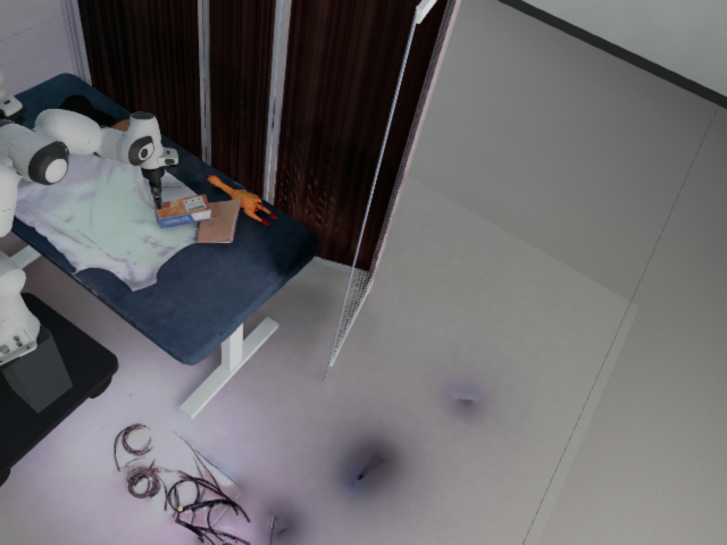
the surface at (60, 124) depth from viewpoint:
159 cm
range the rubber chicken at (245, 196) to the brown spiral notebook at (223, 228):
16 cm
the brown spiral notebook at (223, 228) camera depth:
225 cm
